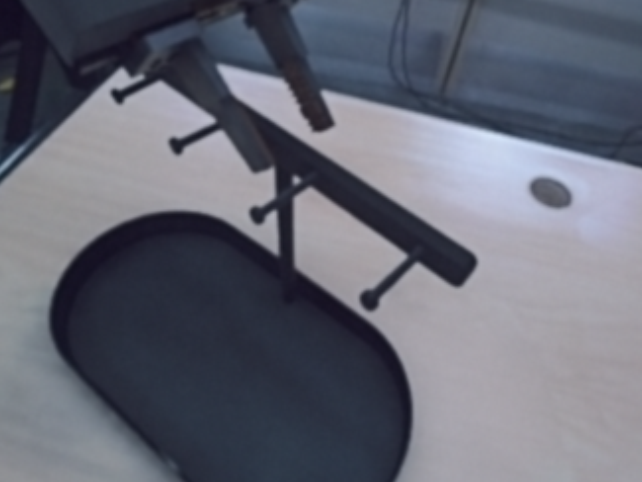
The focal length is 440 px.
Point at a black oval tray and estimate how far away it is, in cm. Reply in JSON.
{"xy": [265, 417], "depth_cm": 32.4}
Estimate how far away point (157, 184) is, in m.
0.450
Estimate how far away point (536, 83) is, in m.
1.572
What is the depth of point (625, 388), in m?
0.373
